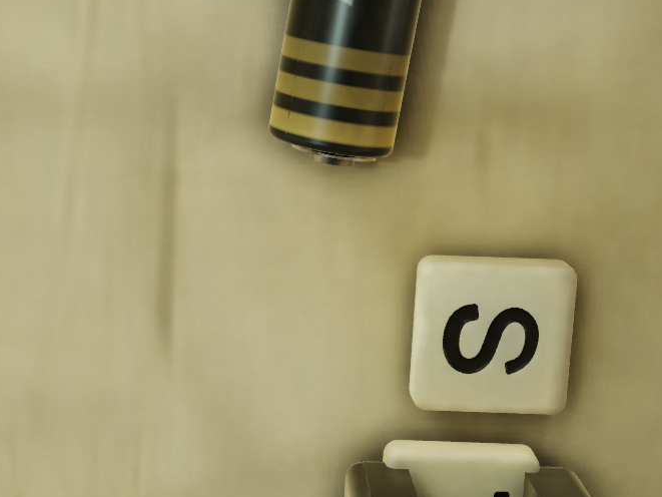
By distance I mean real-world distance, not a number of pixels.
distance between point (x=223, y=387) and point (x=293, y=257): 1.9 centimetres.
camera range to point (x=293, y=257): 16.3 centimetres.
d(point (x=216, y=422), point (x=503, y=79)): 5.6 centimetres.
